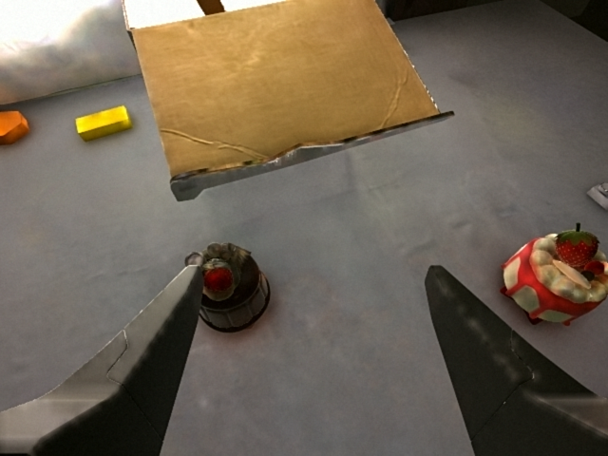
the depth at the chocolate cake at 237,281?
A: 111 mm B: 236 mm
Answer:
B
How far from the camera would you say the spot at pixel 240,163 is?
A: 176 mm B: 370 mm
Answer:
A
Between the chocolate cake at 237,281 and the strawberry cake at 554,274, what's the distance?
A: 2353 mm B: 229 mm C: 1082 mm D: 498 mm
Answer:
B
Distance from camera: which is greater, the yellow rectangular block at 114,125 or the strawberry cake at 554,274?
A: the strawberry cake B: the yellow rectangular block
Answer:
B
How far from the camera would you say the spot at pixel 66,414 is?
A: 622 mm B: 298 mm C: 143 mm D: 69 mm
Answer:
D
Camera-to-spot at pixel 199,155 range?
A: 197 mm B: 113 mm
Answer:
A
